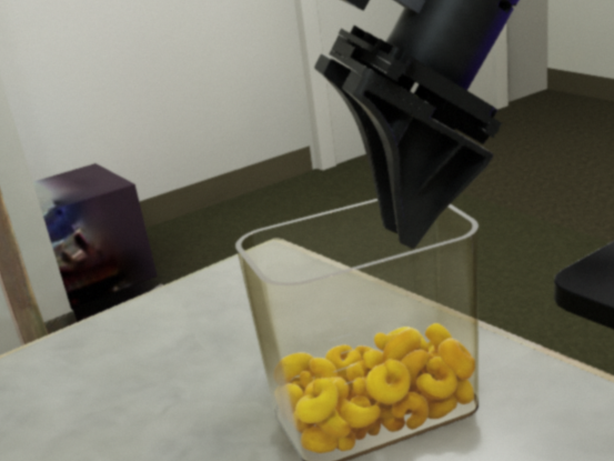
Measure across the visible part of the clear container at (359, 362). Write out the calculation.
Real size ≈ 17.8 cm
Opposite edges: (349, 205), (404, 439)
Apparent size = √((404 − 349)² + (439 − 205)²) = 240 px
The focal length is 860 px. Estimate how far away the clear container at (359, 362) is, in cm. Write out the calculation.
Depth = focal length × real size ÷ apparent size = 860 × 17.8 ÷ 240 = 63.8 cm
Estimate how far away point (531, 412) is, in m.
0.653
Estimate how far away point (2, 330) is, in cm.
221.8
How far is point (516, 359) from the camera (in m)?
0.719
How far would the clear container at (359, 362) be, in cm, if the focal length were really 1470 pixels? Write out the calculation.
Depth = focal length × real size ÷ apparent size = 1470 × 17.8 ÷ 240 = 109.0 cm
